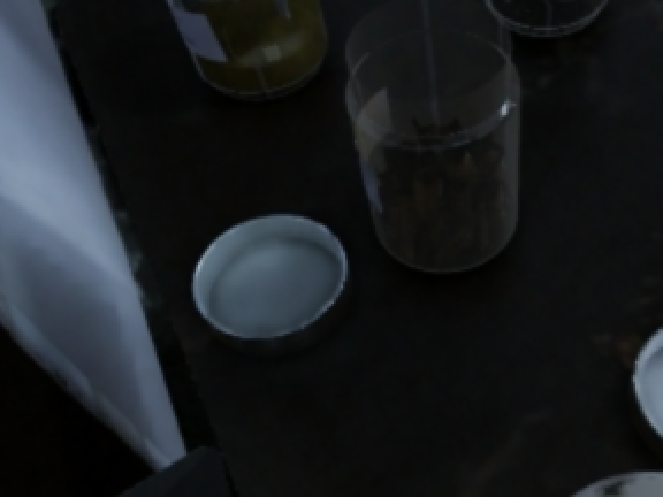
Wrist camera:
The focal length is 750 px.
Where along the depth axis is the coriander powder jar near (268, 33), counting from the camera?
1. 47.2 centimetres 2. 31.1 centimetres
1. 47.2 centimetres
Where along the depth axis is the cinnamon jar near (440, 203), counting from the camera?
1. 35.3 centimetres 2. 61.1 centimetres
1. 35.3 centimetres
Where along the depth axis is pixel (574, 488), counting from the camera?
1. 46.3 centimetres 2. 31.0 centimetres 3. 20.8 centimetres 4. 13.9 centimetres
2. 31.0 centimetres
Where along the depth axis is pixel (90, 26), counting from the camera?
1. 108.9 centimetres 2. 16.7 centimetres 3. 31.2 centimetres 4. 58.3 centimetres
4. 58.3 centimetres
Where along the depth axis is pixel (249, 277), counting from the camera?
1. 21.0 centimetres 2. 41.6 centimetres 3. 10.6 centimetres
2. 41.6 centimetres
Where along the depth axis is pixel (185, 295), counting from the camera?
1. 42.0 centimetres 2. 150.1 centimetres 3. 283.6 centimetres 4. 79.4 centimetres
1. 42.0 centimetres
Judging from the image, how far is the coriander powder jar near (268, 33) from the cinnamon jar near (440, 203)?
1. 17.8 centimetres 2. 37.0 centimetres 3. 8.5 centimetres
1. 17.8 centimetres
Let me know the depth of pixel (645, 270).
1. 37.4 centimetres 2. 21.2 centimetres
1. 37.4 centimetres
